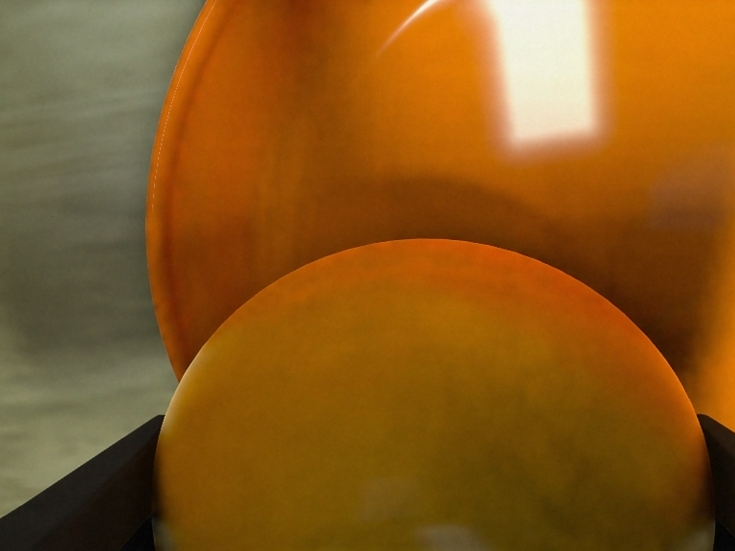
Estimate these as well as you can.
farther from camera (the surface at column 254, row 462 vs the surface at column 189, row 341) ... the surface at column 189, row 341
z offset the surface at column 529, row 199 from the surface at column 566, row 352 ... 1.4 inches
the surface at column 349, row 148 distance to camera ... 4.7 inches
depth at the surface at column 598, row 59 ... 4.3 inches
camera range to the surface at column 367, row 343 ... 3.4 inches
spatial distance the surface at column 349, row 148 to the surface at column 598, row 59 ... 1.5 inches
the surface at column 529, row 199 / the surface at column 367, row 343 distance ... 1.9 inches
